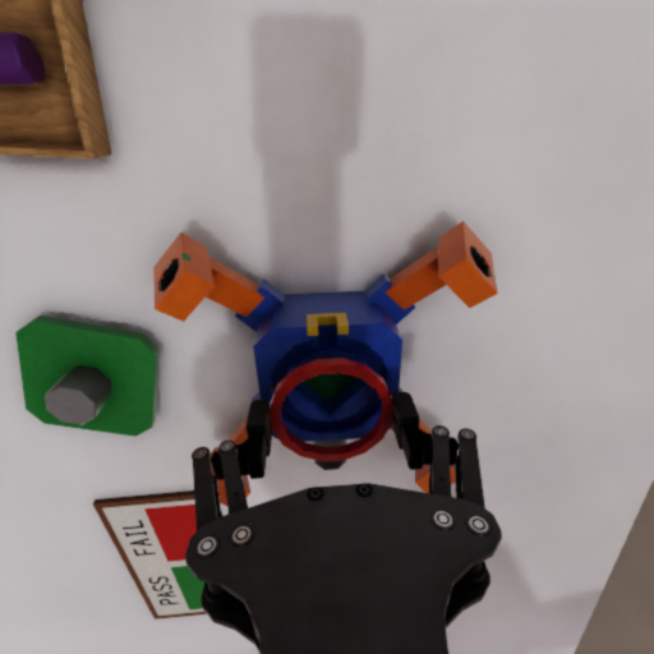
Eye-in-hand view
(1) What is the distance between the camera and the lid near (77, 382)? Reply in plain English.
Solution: The depth is 200 millimetres.
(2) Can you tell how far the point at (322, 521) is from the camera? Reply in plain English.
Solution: It's 117 millimetres away.
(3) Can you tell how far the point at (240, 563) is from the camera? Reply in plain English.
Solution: Looks like 107 millimetres.
